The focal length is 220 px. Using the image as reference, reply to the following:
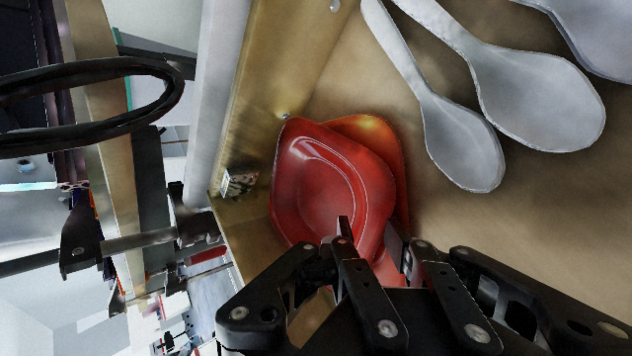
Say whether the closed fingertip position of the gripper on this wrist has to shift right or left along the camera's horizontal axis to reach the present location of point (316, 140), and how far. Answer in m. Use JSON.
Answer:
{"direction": "left", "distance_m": 0.037}

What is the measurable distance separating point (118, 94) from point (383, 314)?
0.619 ft

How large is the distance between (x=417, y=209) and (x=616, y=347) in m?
0.10

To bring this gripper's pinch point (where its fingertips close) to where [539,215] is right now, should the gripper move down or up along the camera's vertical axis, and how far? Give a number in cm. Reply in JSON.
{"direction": "up", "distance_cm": 1.8}

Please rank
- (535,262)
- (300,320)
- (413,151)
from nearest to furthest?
(535,262), (413,151), (300,320)

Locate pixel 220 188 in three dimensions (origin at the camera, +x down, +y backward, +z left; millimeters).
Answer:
(12, -265, 115)

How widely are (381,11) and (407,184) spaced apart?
118 mm

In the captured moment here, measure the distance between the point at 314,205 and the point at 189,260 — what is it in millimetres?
385

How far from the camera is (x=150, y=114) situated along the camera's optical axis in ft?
0.35

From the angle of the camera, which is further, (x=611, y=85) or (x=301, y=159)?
(x=301, y=159)

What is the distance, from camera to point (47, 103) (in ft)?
0.74

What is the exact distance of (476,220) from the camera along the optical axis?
136 millimetres

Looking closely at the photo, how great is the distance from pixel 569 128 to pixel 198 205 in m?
0.34

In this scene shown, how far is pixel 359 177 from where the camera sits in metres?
0.17

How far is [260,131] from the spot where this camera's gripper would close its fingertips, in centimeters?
14.3

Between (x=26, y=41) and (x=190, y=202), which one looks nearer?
(x=190, y=202)

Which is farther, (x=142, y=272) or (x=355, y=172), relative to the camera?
(x=142, y=272)

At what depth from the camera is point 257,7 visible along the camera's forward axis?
5.57 inches

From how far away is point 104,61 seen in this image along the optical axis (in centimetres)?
8.3

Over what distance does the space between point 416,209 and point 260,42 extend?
16.6cm

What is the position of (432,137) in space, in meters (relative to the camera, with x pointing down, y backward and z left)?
(-0.024, -0.132, -0.070)

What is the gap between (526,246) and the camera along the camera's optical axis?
12.0cm

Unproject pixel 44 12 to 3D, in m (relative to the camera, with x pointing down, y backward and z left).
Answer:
(-0.201, -0.268, 0.330)

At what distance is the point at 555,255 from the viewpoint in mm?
113

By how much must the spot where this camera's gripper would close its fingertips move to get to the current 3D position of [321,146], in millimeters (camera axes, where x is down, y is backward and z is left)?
(-66, -31, 32)

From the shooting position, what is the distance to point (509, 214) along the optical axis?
124 mm

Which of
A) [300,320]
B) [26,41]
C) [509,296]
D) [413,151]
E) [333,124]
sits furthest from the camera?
[26,41]
